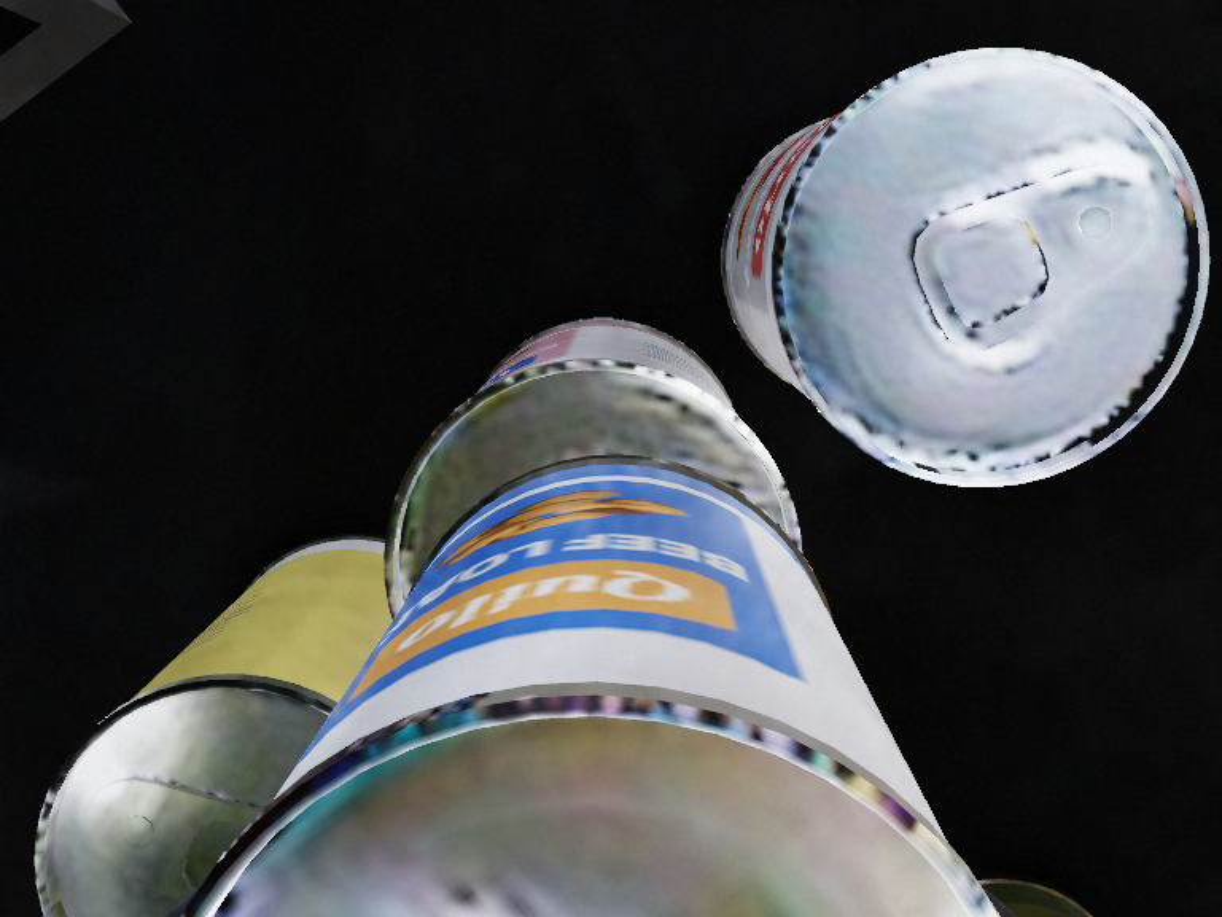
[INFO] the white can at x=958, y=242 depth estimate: 16.7cm
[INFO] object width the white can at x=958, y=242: 5.5cm
